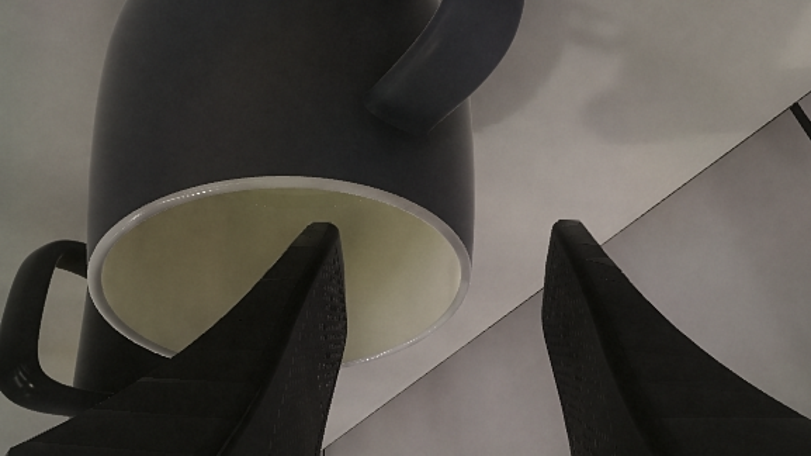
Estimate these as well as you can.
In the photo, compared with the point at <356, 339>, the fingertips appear higher.
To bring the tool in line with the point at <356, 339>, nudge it left.
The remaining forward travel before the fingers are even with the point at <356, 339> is 0.020 m.
